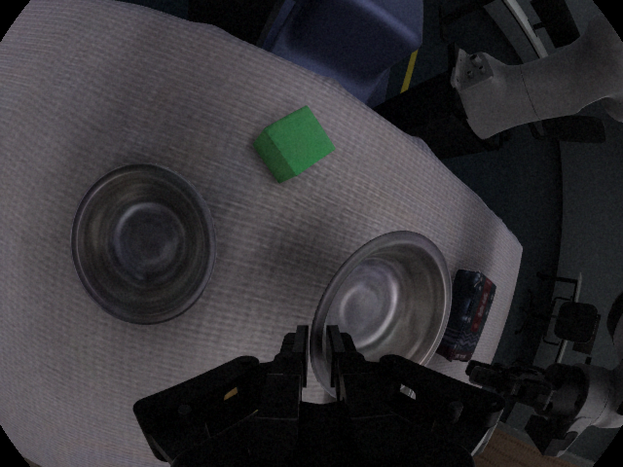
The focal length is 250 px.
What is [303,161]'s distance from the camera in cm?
21.5

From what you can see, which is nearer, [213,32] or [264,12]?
[213,32]

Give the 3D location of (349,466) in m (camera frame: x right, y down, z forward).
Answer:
(0.010, 0.058, 0.043)

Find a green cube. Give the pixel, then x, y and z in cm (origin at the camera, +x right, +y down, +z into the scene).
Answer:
(291, 149), at (-1.7, -7.3, 21.0)

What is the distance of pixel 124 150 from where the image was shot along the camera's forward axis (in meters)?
0.19

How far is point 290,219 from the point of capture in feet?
0.88

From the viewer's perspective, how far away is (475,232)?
0.43 m

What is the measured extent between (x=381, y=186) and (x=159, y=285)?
0.929 feet

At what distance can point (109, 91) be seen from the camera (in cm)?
17.3

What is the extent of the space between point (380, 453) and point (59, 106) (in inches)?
14.07

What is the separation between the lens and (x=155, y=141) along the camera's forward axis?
0.665 ft

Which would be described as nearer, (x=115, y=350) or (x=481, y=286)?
(x=115, y=350)

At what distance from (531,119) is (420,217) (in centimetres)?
30.4

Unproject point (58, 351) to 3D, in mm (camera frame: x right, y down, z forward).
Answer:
(-282, 132, 155)

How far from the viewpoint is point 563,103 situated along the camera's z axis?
0.22m

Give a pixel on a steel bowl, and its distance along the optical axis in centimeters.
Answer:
[136, 213], 20.0 centimeters

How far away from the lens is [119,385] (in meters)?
0.19

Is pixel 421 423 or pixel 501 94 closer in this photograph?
pixel 421 423

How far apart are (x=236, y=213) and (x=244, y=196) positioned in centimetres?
2.0
